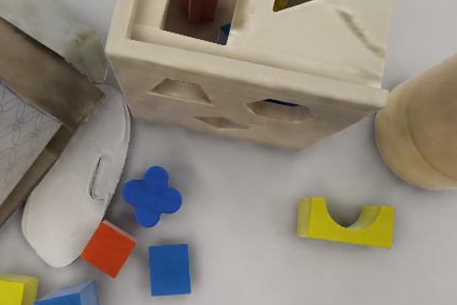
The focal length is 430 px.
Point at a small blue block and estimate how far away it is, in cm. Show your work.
Pixel: (177, 265)
Edge pixels: (168, 245), (171, 295)
Span in pixels = sqrt((171 - 168)^2 + (295 - 245)^2) = 50 px
True span: about 3.6 cm
Depth = focal length * true span / span in pixels = 430 * 3.6 / 50 = 31.0 cm
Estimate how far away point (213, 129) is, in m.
0.33
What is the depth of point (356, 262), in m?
0.33
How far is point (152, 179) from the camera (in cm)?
30.0
